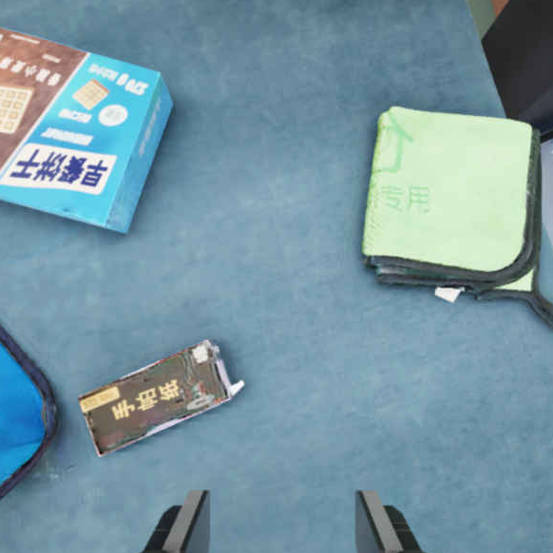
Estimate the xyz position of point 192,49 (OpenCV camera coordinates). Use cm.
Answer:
(-7.9, -21.4, 41.5)

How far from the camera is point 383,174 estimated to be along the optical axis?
37.2 cm

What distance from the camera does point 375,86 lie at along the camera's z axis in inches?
16.21

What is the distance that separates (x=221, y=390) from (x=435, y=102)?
0.325 m

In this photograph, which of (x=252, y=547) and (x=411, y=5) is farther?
(x=411, y=5)

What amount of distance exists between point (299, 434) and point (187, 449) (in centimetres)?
9.4

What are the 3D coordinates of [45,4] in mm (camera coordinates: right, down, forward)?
(-220, -259, 420)

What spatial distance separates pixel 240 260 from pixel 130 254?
0.097 m

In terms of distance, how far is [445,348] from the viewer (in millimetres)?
379

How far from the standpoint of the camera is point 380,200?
1.210 feet

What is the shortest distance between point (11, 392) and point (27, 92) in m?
0.241

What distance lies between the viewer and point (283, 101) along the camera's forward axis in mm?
409

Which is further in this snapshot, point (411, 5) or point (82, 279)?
point (411, 5)

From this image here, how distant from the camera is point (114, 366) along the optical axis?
0.374 metres

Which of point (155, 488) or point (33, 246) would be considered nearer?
point (155, 488)

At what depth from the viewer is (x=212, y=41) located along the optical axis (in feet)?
1.366

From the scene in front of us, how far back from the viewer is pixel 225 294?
38.4 cm

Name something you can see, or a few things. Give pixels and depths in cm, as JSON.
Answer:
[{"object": "small black box", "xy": [150, 404], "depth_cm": 33.8}, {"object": "green cloth", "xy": [442, 186], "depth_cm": 37.3}]
